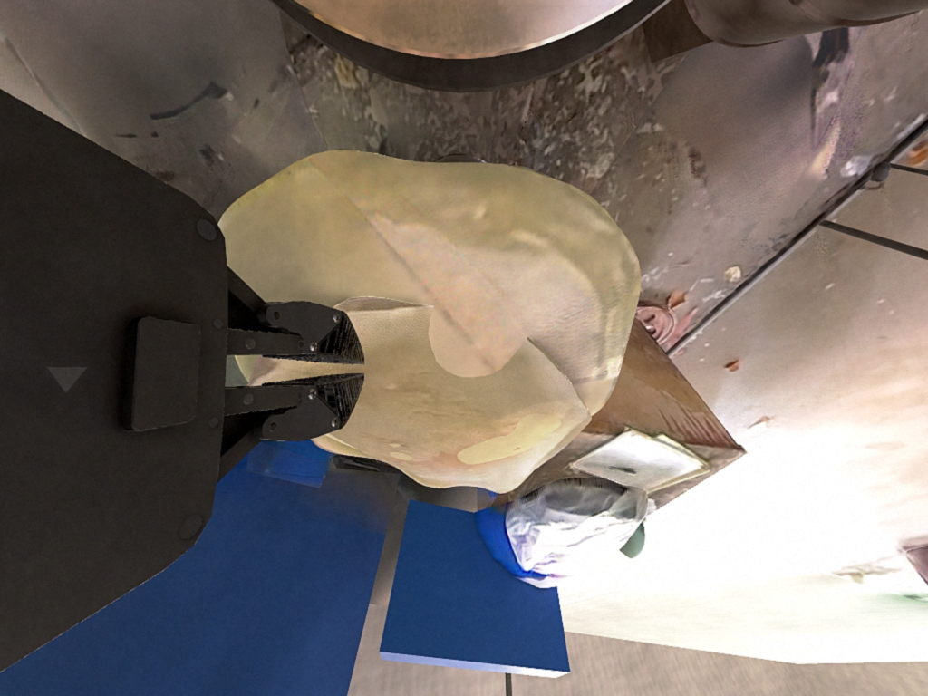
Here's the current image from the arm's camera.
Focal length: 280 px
**Relative to the gripper, is the spot at (622,316) on the left?**
No

**Is my end effector aligned on the spot at (341,279) inside 0.04m?**
No

**Before grasping the spot at (423,256), what lateral and vertical alignment move is needed? Use a full sentence.**
For a straight-on approach to the spot at (423,256), shift the end effector 0.045m right and 0.082m up.

